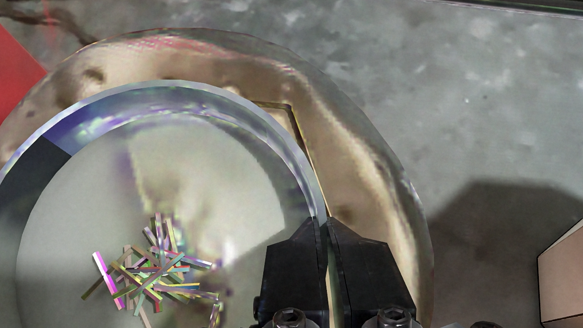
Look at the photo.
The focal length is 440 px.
**Question:** From this vantage point, how far off is point (197, 302)?
**Answer:** About 13.9 centimetres.

**Question:** From this vantage point, how far off is point (169, 318)?
**Answer:** About 13.7 centimetres.

**Question:** From this vantage point, how far off is point (360, 145)?
**Answer:** About 17.6 centimetres.

**Question:** From this vantage point, how far off is point (286, 237)?
**Answer:** About 14.4 centimetres.

**Question:** From this vantage point, how far off is point (287, 154)?
**Answer:** About 14.2 centimetres.

